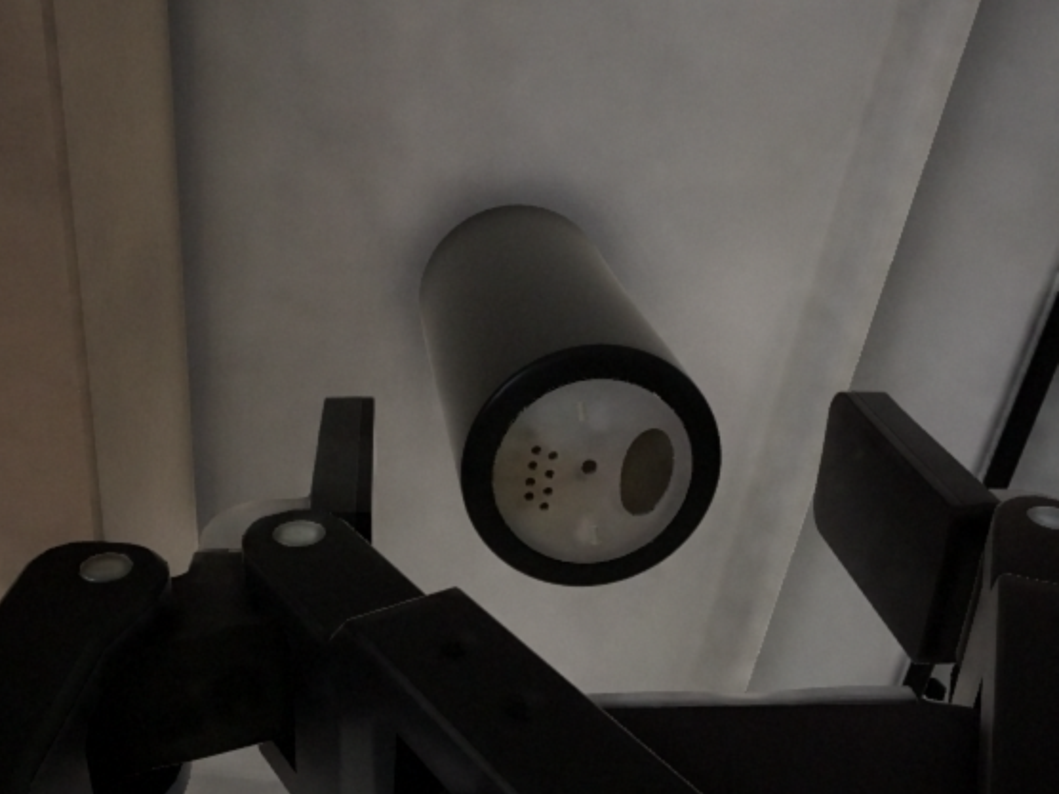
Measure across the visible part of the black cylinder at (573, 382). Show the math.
Real size ≈ 3.7 cm
Edge pixels: (455, 469), (653, 325)
Apparent size = √((653 − 455)² + (469 − 325)²) = 245 px
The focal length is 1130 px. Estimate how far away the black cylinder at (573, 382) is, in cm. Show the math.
Depth = focal length × real size ÷ apparent size = 1130 × 3.7 ÷ 245 = 17.1 cm
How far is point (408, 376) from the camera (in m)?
0.249
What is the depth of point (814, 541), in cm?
32.1
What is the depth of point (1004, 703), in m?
0.084
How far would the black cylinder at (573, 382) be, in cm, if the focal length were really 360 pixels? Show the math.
Depth = focal length × real size ÷ apparent size = 360 × 3.7 ÷ 245 = 5.4 cm
